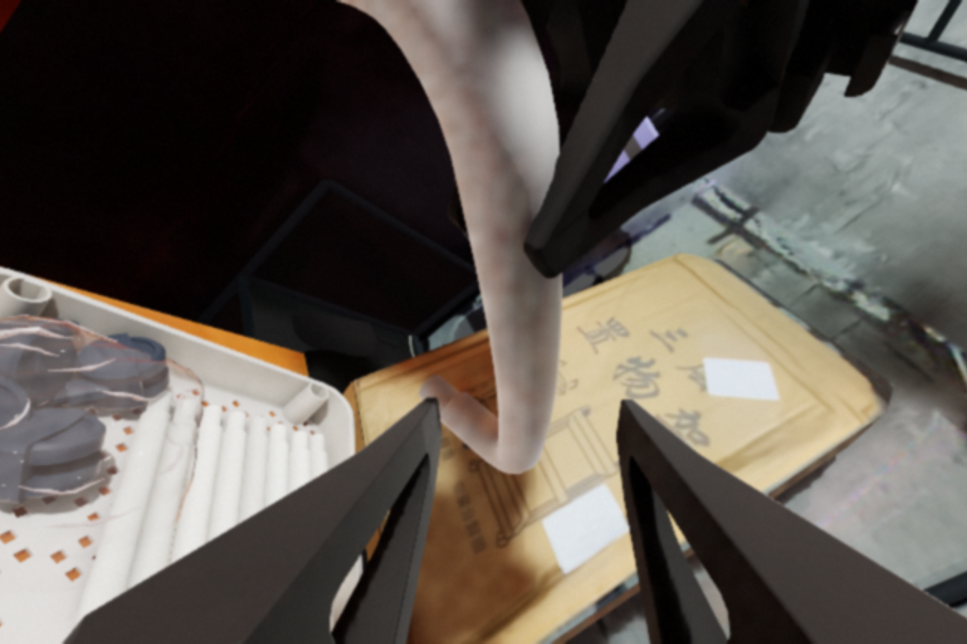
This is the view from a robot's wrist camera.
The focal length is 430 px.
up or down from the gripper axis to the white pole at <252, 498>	down
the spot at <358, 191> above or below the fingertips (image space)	above
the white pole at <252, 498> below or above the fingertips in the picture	below
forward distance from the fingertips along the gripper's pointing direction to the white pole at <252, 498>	12 cm
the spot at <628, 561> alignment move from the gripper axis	right: 7 cm; down: 23 cm
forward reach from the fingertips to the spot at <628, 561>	10 cm
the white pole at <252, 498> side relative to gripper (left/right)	left
